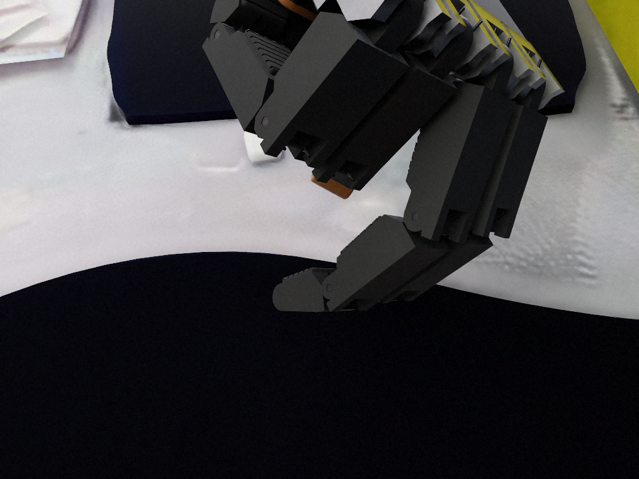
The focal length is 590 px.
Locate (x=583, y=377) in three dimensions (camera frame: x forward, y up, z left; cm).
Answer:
(31.0, -7.3, -14.0)

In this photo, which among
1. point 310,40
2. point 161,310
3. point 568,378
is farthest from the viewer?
point 161,310

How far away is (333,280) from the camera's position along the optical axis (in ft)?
0.81

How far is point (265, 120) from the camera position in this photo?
7.68 inches

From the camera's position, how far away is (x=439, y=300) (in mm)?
346

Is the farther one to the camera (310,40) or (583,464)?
(583,464)

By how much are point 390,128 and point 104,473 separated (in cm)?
21.0

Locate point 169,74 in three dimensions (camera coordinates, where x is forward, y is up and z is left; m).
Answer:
(0.520, 0.147, 0.133)

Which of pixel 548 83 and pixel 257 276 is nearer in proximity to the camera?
pixel 548 83

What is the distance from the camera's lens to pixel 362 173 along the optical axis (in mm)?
228

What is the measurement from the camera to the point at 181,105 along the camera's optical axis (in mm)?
487

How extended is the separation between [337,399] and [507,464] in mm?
88

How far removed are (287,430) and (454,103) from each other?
17.7 centimetres

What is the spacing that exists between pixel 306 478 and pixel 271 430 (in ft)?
0.10

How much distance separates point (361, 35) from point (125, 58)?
42.6 centimetres

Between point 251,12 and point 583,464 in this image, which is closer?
point 251,12

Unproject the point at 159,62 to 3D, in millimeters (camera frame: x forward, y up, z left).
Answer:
(534, 161, 146)

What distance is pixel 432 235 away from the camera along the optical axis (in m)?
0.22

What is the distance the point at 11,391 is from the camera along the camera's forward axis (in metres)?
0.31

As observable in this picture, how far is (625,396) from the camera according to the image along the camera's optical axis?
30.2 cm

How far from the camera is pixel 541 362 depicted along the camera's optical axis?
0.32m

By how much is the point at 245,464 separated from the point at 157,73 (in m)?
0.37

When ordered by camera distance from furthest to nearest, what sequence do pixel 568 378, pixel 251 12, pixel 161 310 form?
pixel 161 310, pixel 568 378, pixel 251 12
